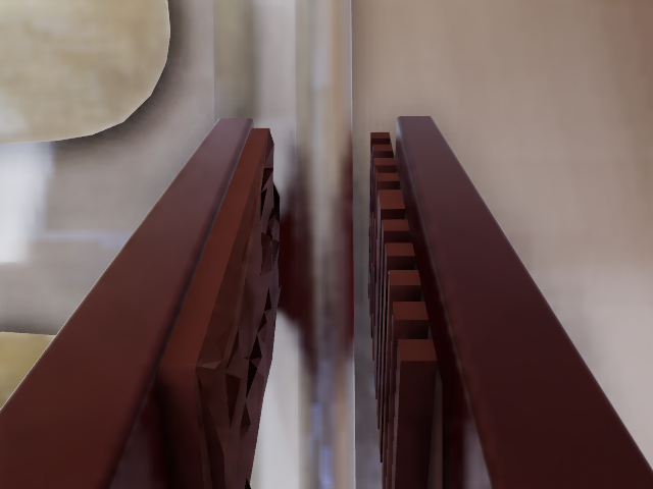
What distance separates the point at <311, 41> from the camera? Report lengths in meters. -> 0.066 m
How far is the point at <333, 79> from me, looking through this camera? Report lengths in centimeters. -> 6.6 cm
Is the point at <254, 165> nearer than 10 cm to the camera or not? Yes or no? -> yes
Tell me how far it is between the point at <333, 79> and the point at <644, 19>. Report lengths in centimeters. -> 6.8 cm
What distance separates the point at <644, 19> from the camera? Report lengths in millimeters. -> 106 mm
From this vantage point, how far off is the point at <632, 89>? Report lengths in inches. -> 4.2 in
